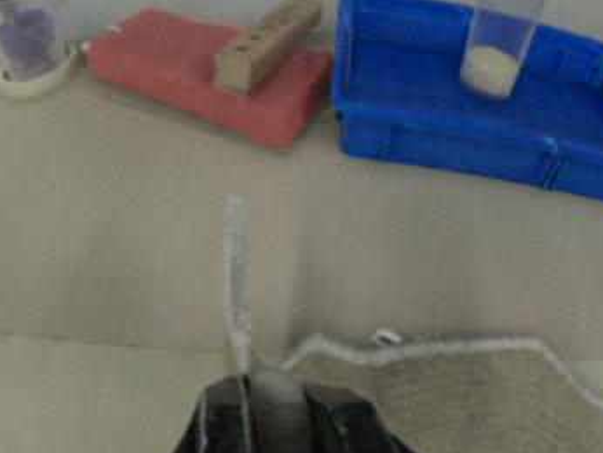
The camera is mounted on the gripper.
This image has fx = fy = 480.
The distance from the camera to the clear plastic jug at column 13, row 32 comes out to 400 millimeters.
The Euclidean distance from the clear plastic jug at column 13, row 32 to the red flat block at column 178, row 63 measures 184 millimeters.
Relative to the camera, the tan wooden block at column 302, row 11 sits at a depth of 426 millimeters.
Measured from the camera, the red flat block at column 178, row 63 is 412 millimeters away.
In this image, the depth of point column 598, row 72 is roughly 509 millimeters.
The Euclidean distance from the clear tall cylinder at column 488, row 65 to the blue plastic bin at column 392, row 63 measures 106 millimeters.
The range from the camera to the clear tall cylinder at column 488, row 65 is 443 millimeters.
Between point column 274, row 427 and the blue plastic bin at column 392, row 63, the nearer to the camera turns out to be point column 274, row 427.
